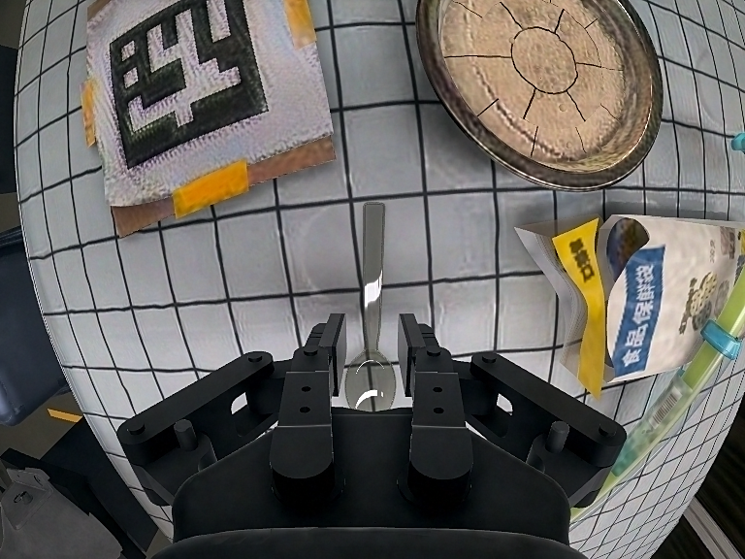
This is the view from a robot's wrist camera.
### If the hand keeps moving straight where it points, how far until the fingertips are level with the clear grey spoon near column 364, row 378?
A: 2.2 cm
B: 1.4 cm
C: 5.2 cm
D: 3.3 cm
D

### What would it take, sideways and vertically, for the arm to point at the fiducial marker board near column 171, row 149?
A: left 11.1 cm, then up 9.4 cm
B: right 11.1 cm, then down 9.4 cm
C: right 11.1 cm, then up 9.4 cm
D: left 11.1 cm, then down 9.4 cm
A

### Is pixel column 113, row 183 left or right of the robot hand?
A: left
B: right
A

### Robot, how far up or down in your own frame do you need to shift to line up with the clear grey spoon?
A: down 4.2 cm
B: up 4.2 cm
A

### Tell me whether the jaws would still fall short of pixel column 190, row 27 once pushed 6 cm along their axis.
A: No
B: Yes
A

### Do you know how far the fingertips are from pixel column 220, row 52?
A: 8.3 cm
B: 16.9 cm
B

